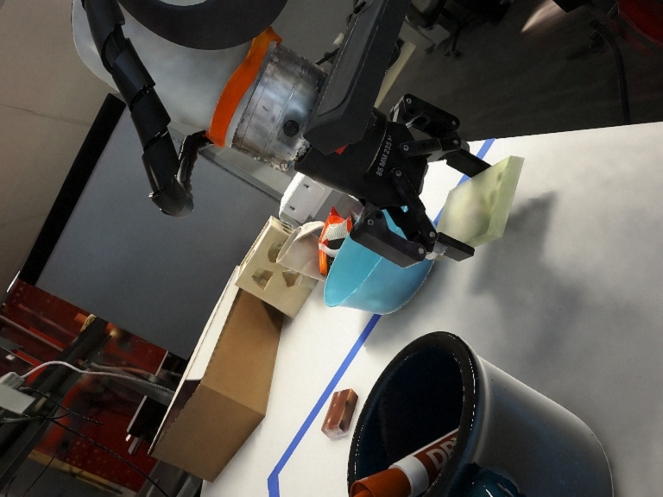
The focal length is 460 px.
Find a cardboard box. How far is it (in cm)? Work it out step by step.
Position in the image: (218, 392)
Edges: (190, 359), (269, 395)
Size in the image = sqrt((269 - 190)^2 + (395 - 359)^2) = 87 px
Physical size ≈ 15.0 cm
Distance = focal length * physical size / size in the image = 460 * 15.0 / 87 = 79.3 cm
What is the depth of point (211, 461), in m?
0.810
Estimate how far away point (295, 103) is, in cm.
32.8
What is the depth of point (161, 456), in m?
0.805
